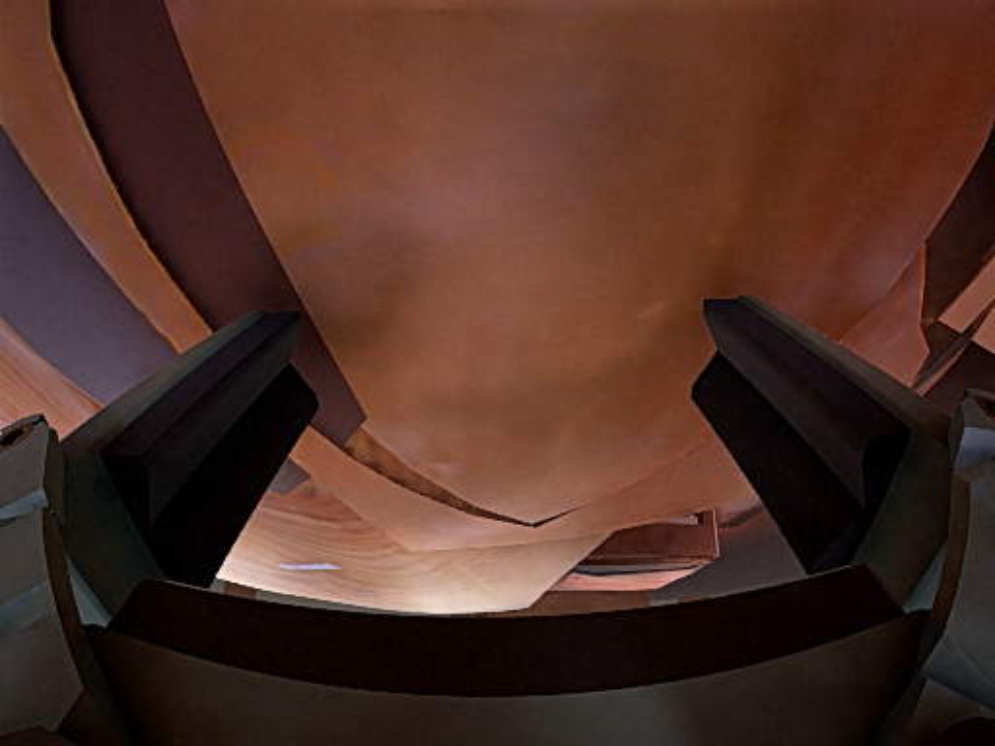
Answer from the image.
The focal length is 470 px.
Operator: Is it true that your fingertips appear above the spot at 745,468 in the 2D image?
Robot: Yes.
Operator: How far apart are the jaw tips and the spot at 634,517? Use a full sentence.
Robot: The gap between the jaw tips and the spot at 634,517 is about 157 mm.
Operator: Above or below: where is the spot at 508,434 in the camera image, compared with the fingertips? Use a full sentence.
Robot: The spot at 508,434 appears below the fingertips in the camera image.
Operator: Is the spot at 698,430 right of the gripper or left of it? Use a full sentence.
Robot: Relative to the gripper, the spot at 698,430 is on the right.
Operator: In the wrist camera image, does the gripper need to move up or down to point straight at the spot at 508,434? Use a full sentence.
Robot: To point straight at the spot at 508,434, the robot's hand shifts in its camera picture down.
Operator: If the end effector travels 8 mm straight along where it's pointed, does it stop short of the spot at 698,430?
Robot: Yes.
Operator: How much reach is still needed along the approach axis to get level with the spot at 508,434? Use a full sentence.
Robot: The forward distance from the fingertips along the gripper's pointing direction to the spot at 508,434 is 16 mm.
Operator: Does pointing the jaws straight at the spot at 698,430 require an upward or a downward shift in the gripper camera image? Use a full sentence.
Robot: Going by the hand-eye camera, the hand must shift toward the spot at 698,430 down.
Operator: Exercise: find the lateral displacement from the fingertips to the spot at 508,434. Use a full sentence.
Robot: Seen from the wrist camera, the spot at 508,434 is offset from the fingertips by 2 mm right.
